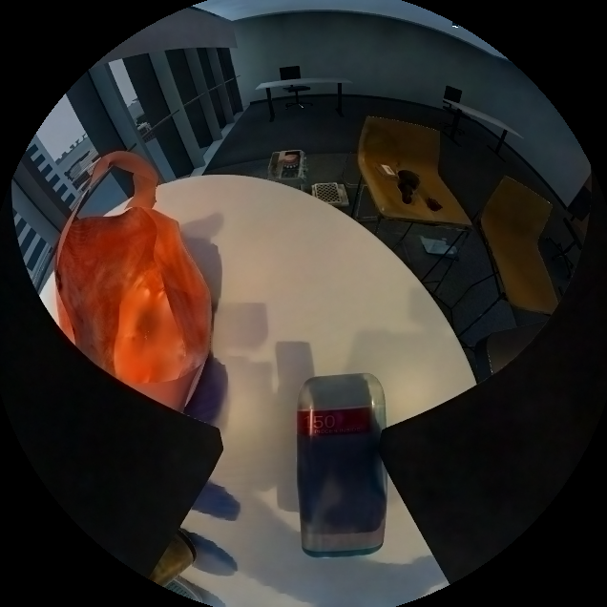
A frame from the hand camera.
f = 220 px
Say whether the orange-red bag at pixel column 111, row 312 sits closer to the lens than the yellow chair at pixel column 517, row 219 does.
Yes.
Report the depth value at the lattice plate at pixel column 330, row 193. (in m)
About 1.743 m.
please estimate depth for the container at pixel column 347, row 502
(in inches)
That's 2.4 in.
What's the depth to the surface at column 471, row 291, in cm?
I'd estimate 129.4 cm.
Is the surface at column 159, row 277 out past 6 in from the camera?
Yes.
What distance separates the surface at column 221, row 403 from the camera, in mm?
Somewhere near 142 mm.
